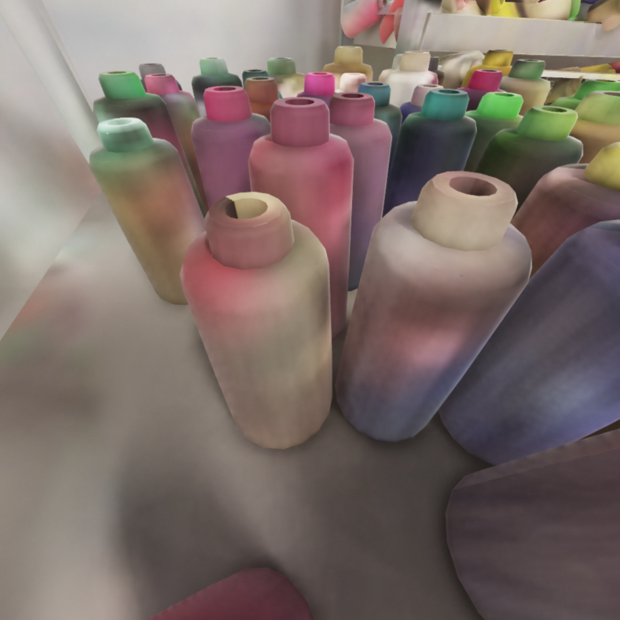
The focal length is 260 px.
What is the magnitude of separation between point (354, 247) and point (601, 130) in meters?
0.165

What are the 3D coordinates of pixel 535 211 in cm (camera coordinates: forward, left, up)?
(12.3, -10.8, 4.7)

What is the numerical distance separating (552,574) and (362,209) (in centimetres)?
17.3

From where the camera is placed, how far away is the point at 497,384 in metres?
0.110

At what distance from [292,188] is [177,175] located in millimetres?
97

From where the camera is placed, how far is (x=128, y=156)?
0.471ft

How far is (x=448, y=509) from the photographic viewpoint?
12.4 cm

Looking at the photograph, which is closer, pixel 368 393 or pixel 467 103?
pixel 368 393

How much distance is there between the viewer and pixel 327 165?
0.105 m

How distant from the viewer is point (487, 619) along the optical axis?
101mm

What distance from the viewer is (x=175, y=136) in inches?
8.37

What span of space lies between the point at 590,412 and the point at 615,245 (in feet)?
0.187

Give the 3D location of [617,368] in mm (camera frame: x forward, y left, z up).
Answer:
(76, -90, -17)

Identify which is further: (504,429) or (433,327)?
(504,429)

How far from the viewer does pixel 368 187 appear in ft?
0.540

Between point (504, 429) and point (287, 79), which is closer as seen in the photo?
point (504, 429)

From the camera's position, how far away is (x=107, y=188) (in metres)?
0.151
